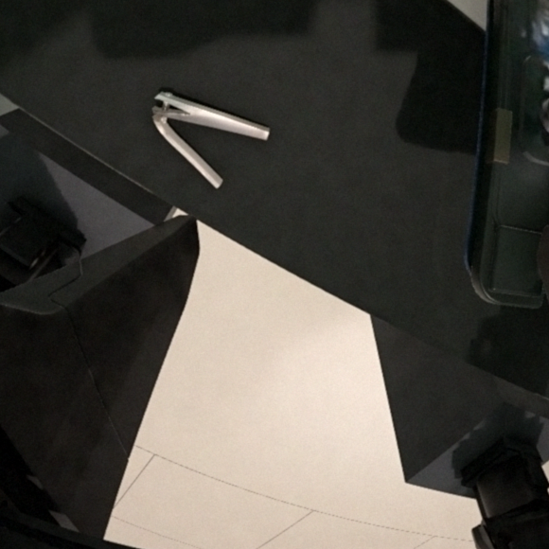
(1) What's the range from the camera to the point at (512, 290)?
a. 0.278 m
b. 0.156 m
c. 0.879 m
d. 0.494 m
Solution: b
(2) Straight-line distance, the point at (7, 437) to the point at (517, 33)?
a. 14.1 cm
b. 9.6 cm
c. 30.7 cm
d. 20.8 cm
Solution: d
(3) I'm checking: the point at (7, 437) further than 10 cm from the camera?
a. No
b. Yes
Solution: a
